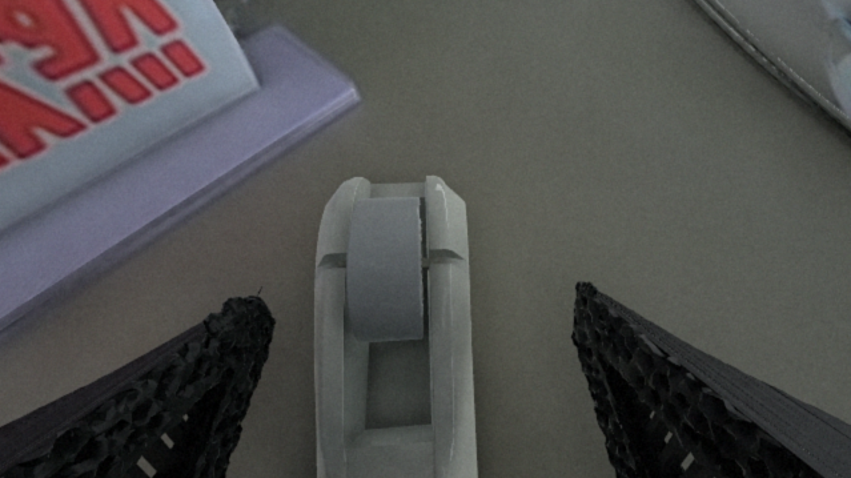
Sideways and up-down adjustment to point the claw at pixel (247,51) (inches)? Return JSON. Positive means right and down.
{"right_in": -4, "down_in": -2}
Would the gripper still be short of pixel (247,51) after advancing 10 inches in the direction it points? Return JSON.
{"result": false}
